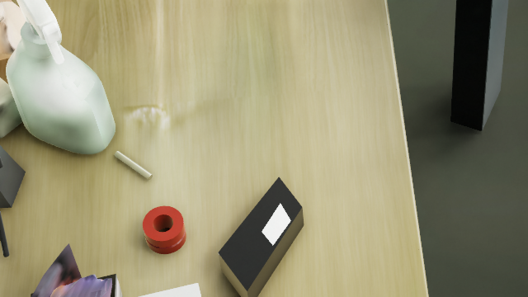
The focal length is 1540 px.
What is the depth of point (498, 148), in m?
2.710
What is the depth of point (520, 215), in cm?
262.9
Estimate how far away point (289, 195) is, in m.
1.781
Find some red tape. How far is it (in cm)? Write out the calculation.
Position in the image: (158, 216)
Edge pixels: (158, 206), (170, 253)
Size in pixels = sqrt((170 - 158)^2 + (253 - 206)^2) = 49 px
Actual size ≈ 5.6 cm
Depth = focal length * actual size / size in pixels = 1540 * 5.6 / 49 = 176.0 cm
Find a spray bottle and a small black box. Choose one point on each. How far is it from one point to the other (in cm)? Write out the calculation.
Spray bottle: pixel (61, 115), depth ≈ 181.8 cm
Small black box: pixel (256, 262), depth ≈ 173.3 cm
Gap in the image plane ≈ 28.5 cm
Depth gap = 181.8 - 173.3 = 8.5 cm
Straight-line distance = sqrt(gap in the image plane^2 + depth gap^2) = sqrt(28.5^2 + 8.5^2) = 29.7 cm
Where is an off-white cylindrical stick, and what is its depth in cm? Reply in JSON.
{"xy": [131, 165], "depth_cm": 186.0}
